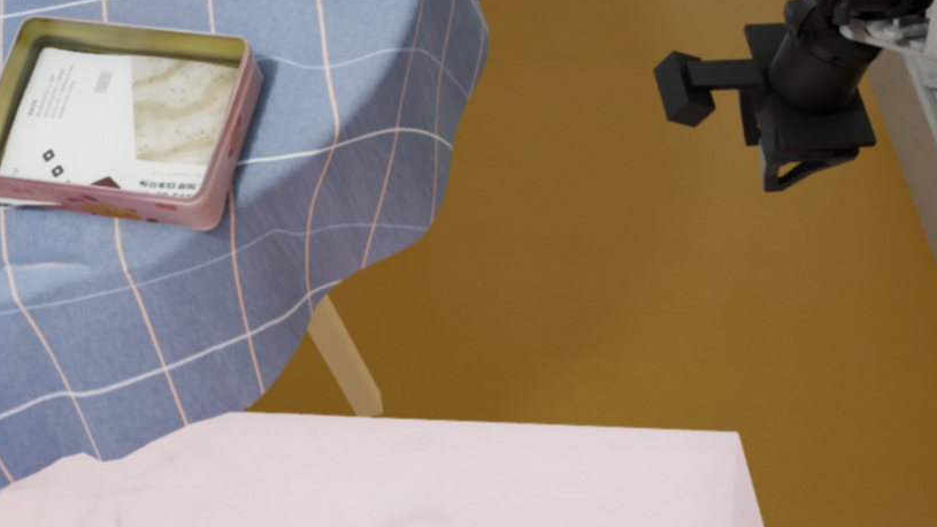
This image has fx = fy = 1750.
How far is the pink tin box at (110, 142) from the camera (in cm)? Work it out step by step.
True span ~ 16.3 cm
Endpoints: (100, 216), (128, 24)
Span in the image = sqrt((128 - 100)**2 + (216 - 24)**2) = 194 px
Distance = focal length * true span / span in the image = 1750 * 16.3 / 194 = 147.0 cm
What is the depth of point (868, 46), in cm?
111.6
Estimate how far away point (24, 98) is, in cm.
144.9
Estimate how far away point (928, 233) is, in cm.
191.5
